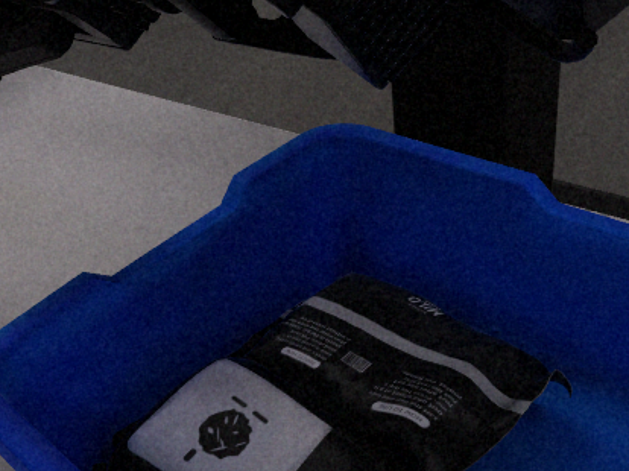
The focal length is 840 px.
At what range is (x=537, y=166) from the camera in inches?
43.75

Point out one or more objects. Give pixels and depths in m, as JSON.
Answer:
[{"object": "black packet", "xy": [260, 445], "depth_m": 0.319}]

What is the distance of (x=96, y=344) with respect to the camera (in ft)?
1.13

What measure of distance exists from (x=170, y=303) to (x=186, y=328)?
0.051ft

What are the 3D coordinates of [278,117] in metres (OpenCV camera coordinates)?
(-0.097, -0.315, 2.246)

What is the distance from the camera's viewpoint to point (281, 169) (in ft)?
1.33

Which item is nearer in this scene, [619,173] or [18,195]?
[18,195]

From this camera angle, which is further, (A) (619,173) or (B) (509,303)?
(A) (619,173)

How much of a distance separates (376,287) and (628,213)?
0.99 meters

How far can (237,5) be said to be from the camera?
335 millimetres

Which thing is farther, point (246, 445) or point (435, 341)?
point (435, 341)

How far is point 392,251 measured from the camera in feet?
1.41

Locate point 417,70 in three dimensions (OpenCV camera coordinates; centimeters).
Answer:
(11.9, -19.4, 101.1)

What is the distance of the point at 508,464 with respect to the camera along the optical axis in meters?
0.35

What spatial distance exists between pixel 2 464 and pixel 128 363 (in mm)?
79

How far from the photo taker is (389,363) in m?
0.35

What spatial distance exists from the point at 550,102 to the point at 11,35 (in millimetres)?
874

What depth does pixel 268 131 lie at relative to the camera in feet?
1.96
